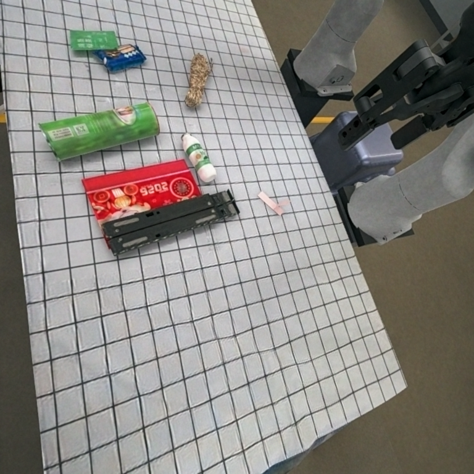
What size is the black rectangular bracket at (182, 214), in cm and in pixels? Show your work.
Real span ≈ 26.3 cm
Edge pixels: (109, 239), (233, 198)
Span in the image = √((233 - 109)² + (239 - 198)²) = 131 px
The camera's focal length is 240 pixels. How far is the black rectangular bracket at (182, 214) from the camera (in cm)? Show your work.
Depth = focal length × real span / span in the image = 240 × 26.3 / 131 = 48.2 cm
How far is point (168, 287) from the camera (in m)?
0.465
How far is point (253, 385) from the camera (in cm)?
46.2
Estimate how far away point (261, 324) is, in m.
0.502
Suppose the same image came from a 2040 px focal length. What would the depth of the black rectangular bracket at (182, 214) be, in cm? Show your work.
Depth = focal length × real span / span in the image = 2040 × 26.3 / 131 = 409.6 cm
